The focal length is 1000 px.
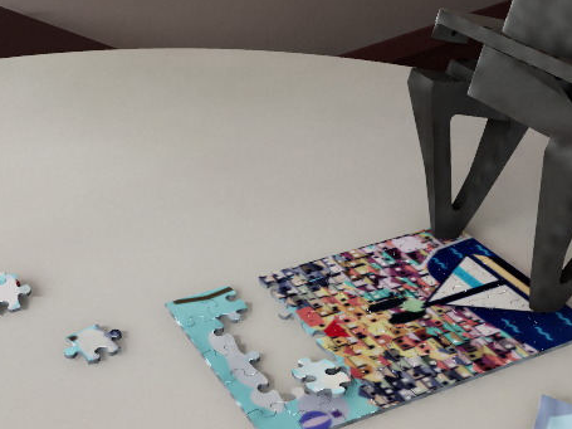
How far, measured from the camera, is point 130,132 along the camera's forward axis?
0.583 meters

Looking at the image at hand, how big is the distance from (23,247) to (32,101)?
0.604 feet

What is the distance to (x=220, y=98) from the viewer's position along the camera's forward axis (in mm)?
628

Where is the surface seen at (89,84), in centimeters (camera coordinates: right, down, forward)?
(-13.0, -8.6, 65.0)

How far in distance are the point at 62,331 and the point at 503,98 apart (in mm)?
201

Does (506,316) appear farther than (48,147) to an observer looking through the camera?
No

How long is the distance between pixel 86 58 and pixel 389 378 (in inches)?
15.75

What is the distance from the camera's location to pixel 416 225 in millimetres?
486

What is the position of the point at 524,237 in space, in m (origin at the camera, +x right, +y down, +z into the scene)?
(0.112, 0.010, 0.477)

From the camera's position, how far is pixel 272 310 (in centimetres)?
42.4

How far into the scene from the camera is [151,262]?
0.457 m

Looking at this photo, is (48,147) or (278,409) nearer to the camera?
(278,409)

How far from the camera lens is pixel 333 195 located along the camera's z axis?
51.4 centimetres

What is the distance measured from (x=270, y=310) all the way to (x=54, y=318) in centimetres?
9.1

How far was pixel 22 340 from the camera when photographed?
0.405 metres

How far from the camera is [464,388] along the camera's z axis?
38.1 centimetres
